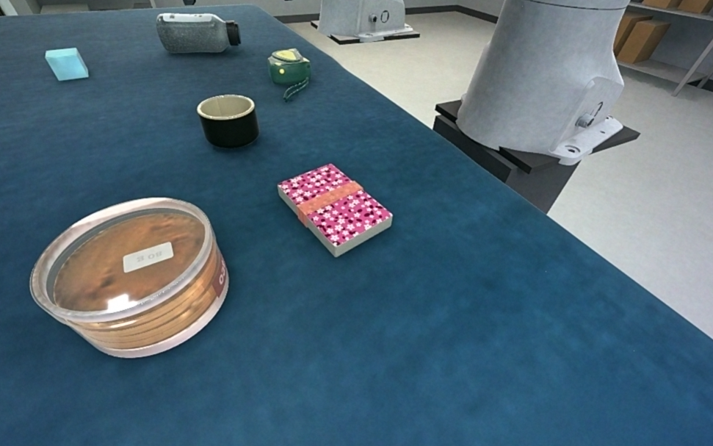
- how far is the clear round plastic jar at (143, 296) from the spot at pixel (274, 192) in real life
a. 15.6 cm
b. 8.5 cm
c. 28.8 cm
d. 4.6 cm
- a
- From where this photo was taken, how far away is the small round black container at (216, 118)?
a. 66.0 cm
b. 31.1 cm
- b
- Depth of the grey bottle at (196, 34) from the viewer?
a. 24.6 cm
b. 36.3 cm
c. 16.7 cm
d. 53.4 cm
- d
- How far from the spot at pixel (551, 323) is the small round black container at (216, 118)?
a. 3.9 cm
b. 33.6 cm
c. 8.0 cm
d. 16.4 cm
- b
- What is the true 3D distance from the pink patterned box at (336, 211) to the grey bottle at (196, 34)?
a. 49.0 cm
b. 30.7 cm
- a
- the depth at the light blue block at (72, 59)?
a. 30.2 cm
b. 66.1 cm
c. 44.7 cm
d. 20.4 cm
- c
